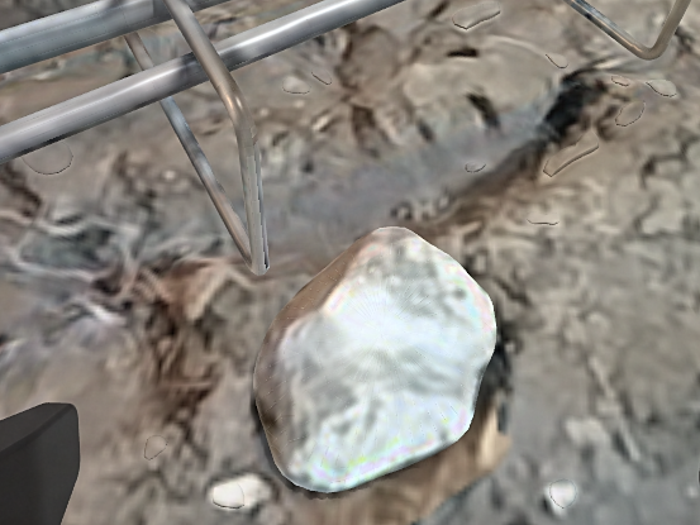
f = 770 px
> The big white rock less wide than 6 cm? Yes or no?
no
